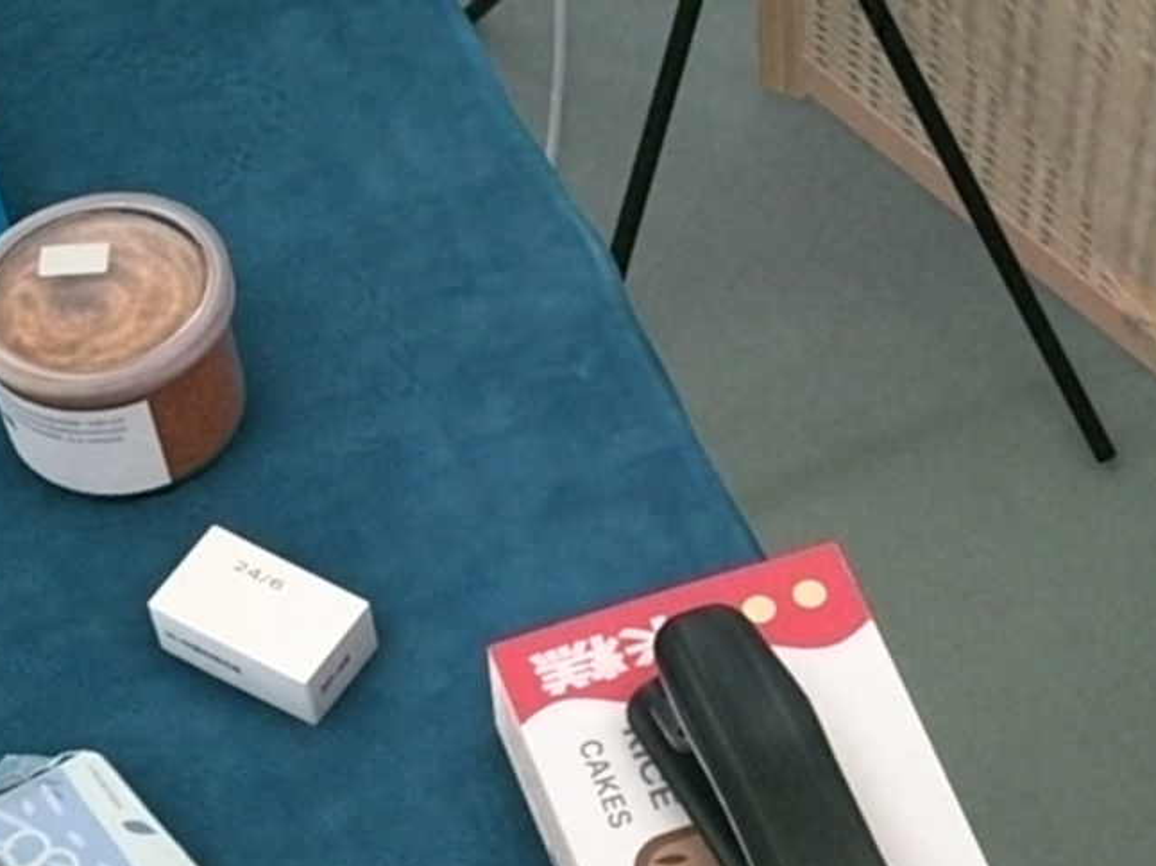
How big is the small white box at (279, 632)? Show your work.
True size ≈ 6.8 cm
Edge pixels: (170, 577), (357, 672)
Size in pixels = sqrt((357 - 170)^2 + (672 - 577)^2) = 210 px
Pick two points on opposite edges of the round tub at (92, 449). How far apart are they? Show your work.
True size ≈ 8.1 cm
Edge pixels: (11, 439), (246, 396)
Size in pixels = sqrt((246 - 11)^2 + (439 - 396)^2) = 239 px
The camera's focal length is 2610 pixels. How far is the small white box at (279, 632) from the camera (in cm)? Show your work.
Depth = focal length * true size / size in pixels = 2610 * 6.8 / 210 = 84.5 cm
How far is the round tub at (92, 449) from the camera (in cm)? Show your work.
Depth = focal length * true size / size in pixels = 2610 * 8.1 / 239 = 88.5 cm
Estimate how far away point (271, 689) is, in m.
0.846
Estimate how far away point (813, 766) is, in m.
0.718
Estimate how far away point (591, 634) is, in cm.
80.0
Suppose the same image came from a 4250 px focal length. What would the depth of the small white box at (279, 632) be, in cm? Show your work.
Depth = focal length * true size / size in pixels = 4250 * 6.8 / 210 = 137.6 cm
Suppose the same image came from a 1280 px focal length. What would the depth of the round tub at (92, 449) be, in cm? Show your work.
Depth = focal length * true size / size in pixels = 1280 * 8.1 / 239 = 43.4 cm
